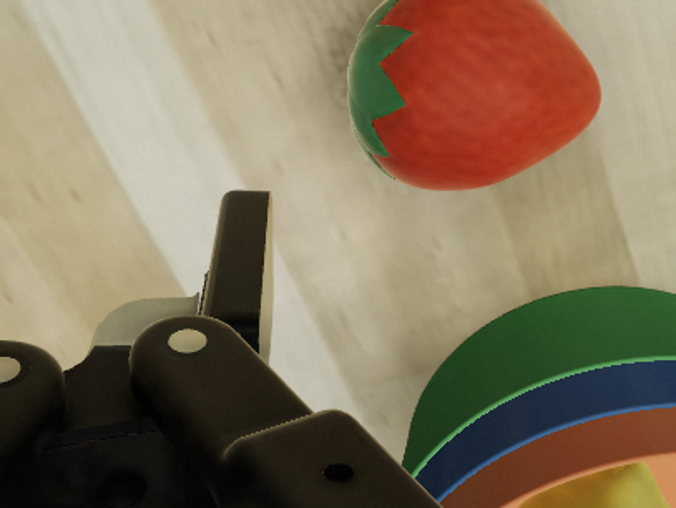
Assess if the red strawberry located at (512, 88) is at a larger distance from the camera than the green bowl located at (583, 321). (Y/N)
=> N
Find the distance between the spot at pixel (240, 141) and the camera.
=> Maybe 25.5 centimetres.
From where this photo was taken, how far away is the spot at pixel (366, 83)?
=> Roughly 21.1 centimetres from the viewpoint.
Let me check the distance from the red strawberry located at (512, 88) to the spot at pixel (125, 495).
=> Approximately 12.0 centimetres.
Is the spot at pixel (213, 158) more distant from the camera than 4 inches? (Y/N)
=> Y
